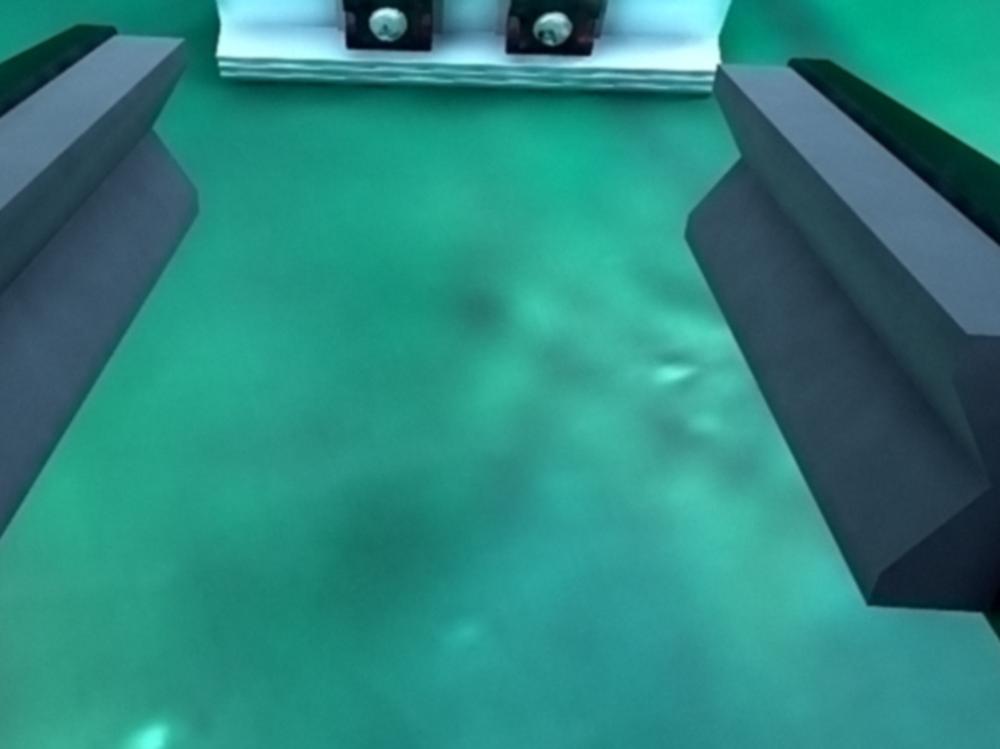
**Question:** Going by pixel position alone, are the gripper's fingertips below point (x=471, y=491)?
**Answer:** No.

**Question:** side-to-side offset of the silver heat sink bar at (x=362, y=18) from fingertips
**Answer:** 1.6cm to the left or so.

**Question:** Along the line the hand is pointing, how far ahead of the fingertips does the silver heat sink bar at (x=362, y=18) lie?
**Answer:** Approximately 7.4cm.

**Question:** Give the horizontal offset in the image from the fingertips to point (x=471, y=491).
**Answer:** Around 0.5cm to the right.

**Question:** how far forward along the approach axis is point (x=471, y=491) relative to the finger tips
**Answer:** Point (x=471, y=491): 1.1cm.

